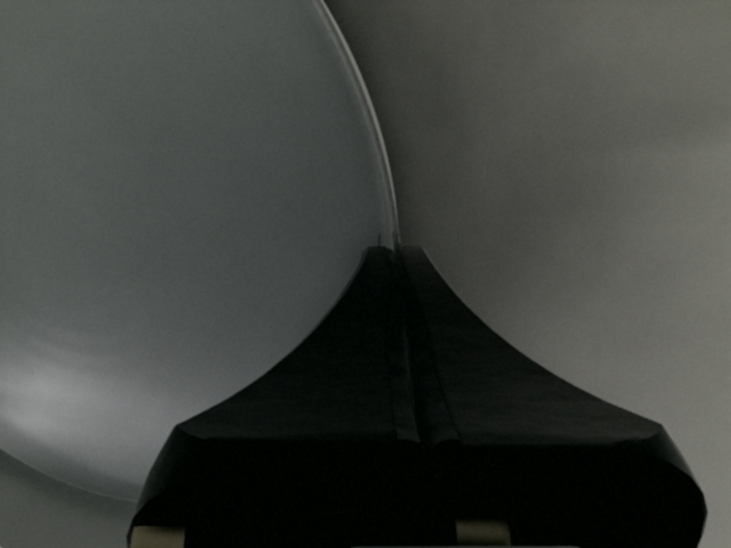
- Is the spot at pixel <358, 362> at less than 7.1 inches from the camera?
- Yep
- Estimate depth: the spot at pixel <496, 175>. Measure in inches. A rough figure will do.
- 6 inches
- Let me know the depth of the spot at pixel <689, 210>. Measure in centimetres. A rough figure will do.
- 14 centimetres
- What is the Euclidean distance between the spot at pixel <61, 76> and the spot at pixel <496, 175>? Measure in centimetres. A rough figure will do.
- 10 centimetres
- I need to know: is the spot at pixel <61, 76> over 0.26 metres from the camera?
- Nope
